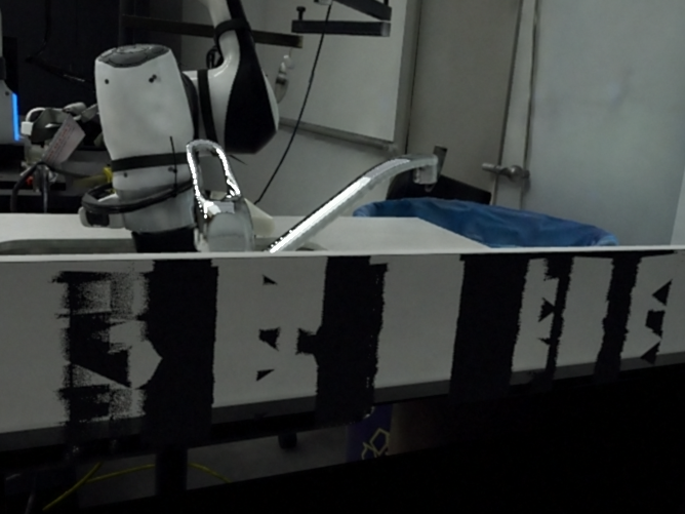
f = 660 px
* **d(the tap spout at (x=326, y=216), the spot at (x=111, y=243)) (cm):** 37.3
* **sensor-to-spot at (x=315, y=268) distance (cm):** 41.7
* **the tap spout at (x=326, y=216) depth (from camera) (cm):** 56.5
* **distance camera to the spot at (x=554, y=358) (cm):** 49.7
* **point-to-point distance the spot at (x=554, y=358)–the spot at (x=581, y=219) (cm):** 119.8
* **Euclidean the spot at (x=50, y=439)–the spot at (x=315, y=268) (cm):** 17.8
